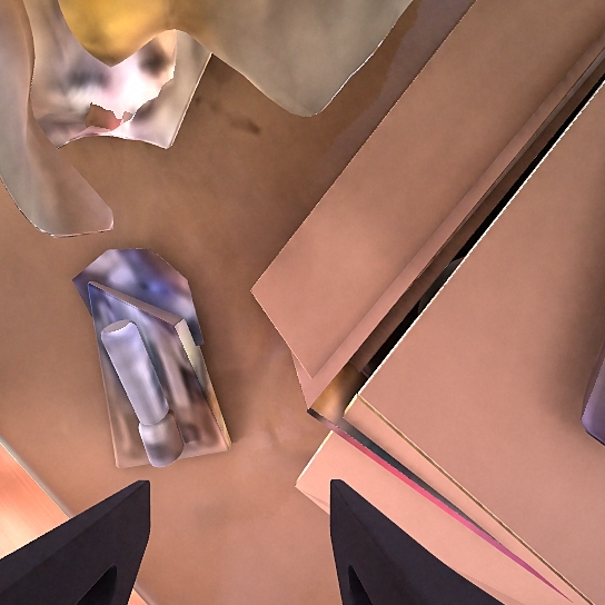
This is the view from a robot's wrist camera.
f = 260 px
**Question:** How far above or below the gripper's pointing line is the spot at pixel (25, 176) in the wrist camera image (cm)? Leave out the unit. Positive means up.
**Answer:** +8.8

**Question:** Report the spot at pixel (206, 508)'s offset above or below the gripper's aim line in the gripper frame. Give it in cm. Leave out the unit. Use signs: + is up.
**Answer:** -15.0

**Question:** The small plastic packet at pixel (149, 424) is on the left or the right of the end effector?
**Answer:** left

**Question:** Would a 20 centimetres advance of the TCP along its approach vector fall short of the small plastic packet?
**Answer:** no

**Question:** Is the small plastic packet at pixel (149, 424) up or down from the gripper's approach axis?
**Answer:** down

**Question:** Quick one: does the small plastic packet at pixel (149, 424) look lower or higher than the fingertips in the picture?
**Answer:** higher

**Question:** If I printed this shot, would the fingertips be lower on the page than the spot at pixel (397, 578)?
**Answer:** no

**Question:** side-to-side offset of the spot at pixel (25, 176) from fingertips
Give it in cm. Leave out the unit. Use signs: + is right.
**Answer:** -6.8

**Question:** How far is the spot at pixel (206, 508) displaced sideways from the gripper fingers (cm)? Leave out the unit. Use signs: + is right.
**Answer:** -4.8

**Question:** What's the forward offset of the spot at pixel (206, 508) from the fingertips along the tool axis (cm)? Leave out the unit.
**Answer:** 16.6

